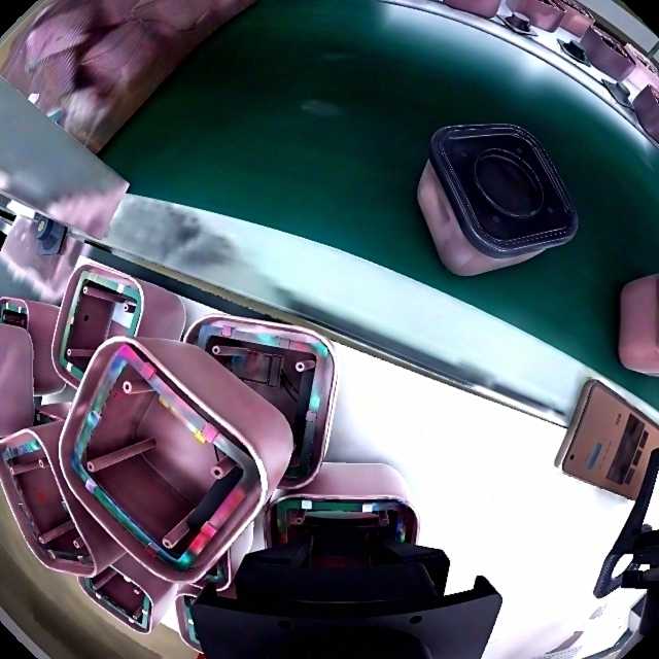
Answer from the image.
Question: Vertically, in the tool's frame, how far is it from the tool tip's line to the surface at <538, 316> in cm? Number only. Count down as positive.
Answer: -14.6

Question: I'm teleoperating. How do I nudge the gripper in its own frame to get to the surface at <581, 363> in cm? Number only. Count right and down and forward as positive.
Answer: (+20.0, -10.7, +1.6)

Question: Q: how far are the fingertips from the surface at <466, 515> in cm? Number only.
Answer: 10.0

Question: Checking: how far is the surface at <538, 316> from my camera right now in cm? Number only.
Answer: 19.8

